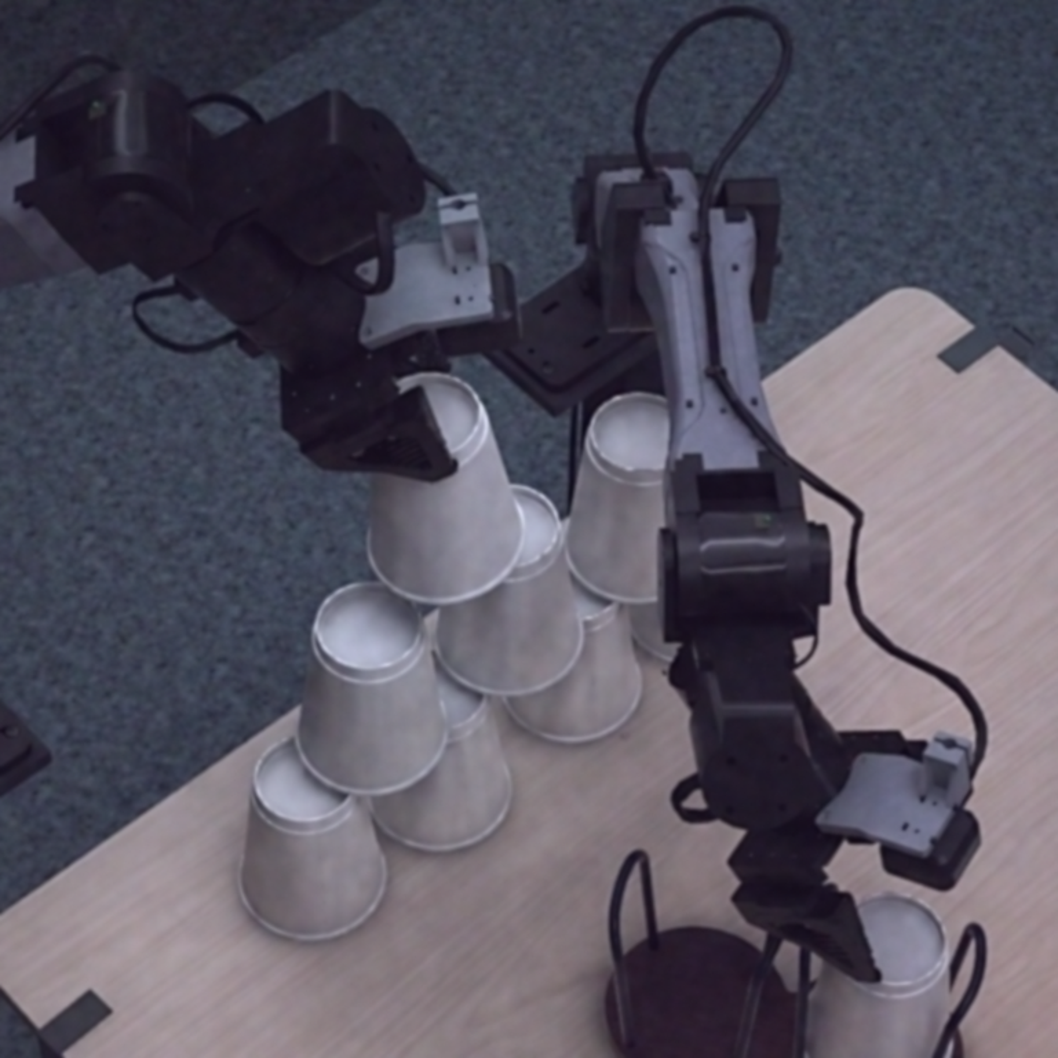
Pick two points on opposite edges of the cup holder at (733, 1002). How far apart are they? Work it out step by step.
Actual size ≈ 10.9 cm
Edges: (611, 952), (811, 962)
Size in the image = √((811 - 611)² + (962 - 952)²) = 200 px
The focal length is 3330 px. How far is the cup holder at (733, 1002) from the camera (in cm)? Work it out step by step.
Distance = focal length · actual size / size in the image = 3330 · 10.9 / 200 = 181.5 cm
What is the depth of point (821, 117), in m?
3.270
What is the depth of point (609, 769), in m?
2.044
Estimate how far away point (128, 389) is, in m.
3.049
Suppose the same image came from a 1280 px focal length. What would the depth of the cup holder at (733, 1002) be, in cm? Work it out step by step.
Distance = focal length · actual size / size in the image = 1280 · 10.9 / 200 = 69.8 cm
